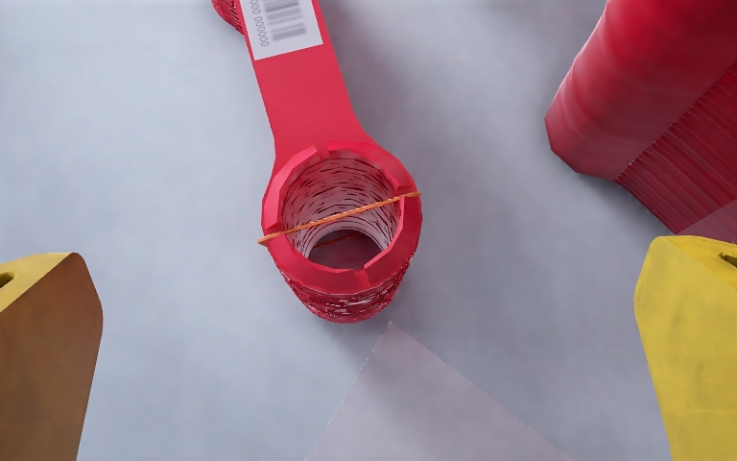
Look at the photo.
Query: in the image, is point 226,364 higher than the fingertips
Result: No.
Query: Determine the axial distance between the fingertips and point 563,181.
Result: Point 563,181: 128 millimeters.
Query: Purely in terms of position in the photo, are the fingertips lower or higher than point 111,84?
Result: The fingertips are lower in the photo.
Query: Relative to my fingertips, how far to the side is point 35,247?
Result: Probably 114 millimeters left.
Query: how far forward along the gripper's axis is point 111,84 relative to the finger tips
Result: Approximately 160 millimeters.
